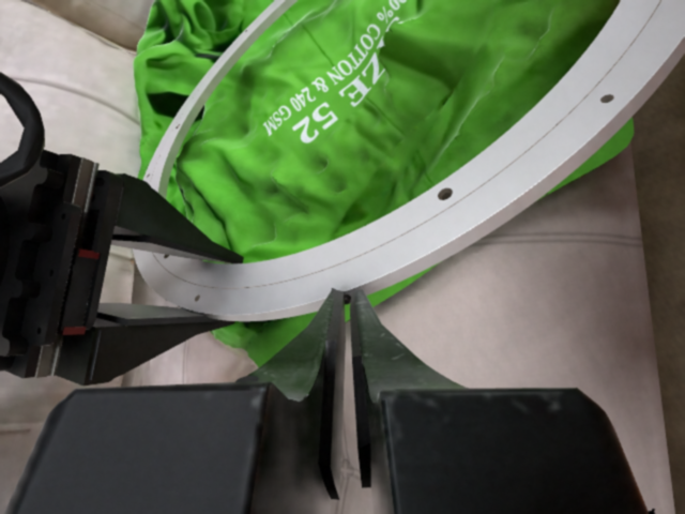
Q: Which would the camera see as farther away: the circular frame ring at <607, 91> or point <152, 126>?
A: The farther one is point <152, 126>.
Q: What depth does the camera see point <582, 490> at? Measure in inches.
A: Around 1.2 inches.
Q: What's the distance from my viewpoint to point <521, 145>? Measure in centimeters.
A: Somewhere near 14.1 centimeters.
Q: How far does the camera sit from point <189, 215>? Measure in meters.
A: Roughly 0.391 meters.
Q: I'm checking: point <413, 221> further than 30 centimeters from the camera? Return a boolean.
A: False
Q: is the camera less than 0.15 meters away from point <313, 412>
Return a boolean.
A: True
